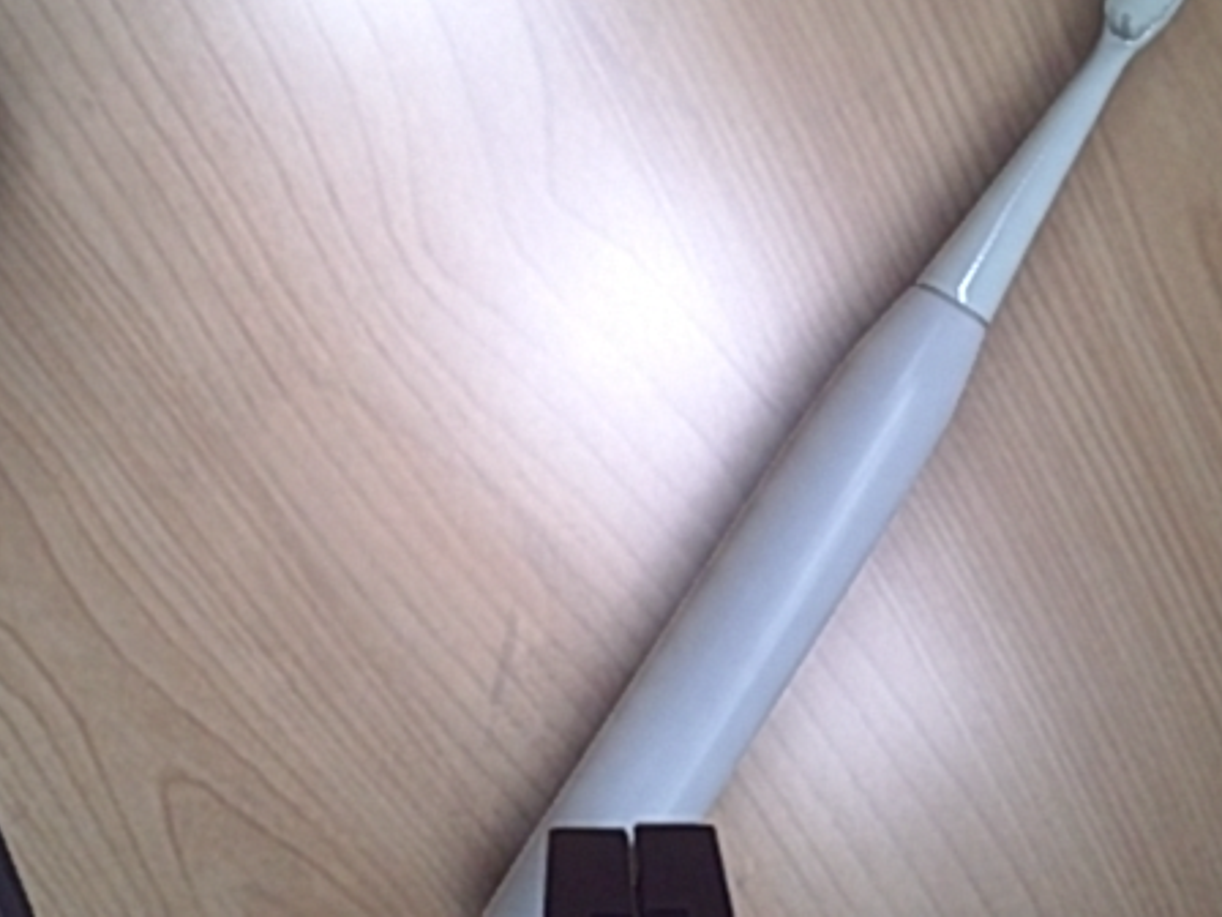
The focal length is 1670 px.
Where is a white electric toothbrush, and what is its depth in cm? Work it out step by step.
Position in the image: (737, 648)
Edge pixels: (815, 398), (921, 466)
Size in the image = sqrt((921 - 815)**2 + (466 - 398)**2) = 126 px
True size ~ 2.2 cm
Depth = focal length * true size / size in the image = 1670 * 2.2 / 126 = 29.2 cm
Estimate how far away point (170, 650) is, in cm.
29.8
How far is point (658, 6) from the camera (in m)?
0.296
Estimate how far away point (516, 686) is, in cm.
31.1
